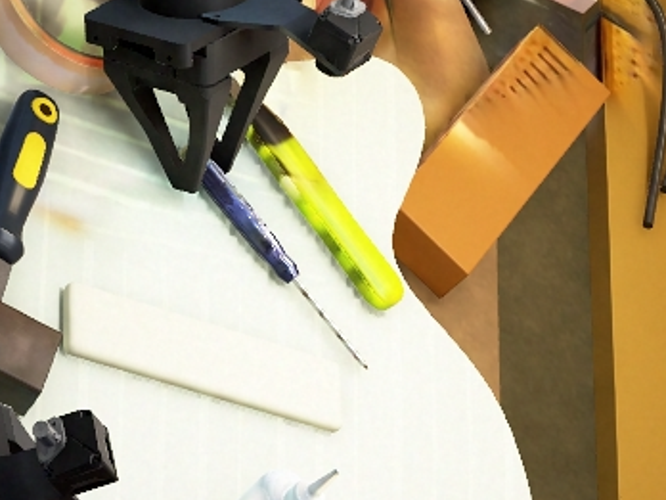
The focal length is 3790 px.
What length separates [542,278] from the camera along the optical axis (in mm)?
2209

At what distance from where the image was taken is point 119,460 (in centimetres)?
180.5

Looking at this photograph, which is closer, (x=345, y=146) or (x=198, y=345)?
(x=198, y=345)

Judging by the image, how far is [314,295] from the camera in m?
1.931

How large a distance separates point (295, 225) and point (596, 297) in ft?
1.053

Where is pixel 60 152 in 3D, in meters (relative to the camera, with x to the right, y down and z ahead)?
(-0.136, -0.049, 1.886)

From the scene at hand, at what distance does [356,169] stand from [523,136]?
222mm

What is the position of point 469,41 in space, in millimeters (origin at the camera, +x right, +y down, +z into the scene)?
(81, -124, 2256)

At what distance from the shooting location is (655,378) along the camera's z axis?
2.188 metres

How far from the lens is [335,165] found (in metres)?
1.988

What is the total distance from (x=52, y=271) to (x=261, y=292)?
0.122 m

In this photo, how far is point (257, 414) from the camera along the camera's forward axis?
1.868 metres

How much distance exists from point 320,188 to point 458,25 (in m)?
0.332

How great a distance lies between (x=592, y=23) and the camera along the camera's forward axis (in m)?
2.328

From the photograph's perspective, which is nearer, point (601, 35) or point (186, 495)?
point (186, 495)

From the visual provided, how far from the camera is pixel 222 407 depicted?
1.859 metres

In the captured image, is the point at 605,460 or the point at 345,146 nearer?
the point at 345,146
